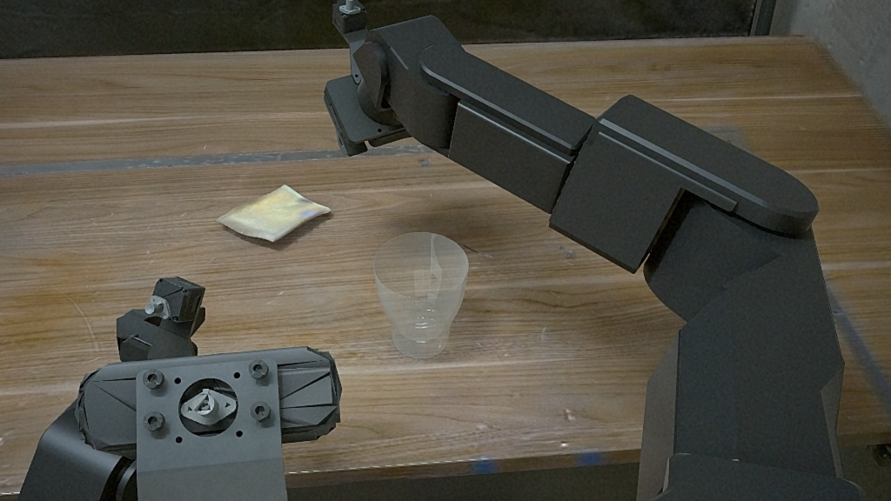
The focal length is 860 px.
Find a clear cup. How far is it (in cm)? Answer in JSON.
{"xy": [411, 287], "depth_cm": 87.3}
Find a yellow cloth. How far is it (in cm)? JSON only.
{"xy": [263, 217], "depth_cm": 98.2}
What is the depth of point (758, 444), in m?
0.40
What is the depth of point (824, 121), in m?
1.19
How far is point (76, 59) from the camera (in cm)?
125.4
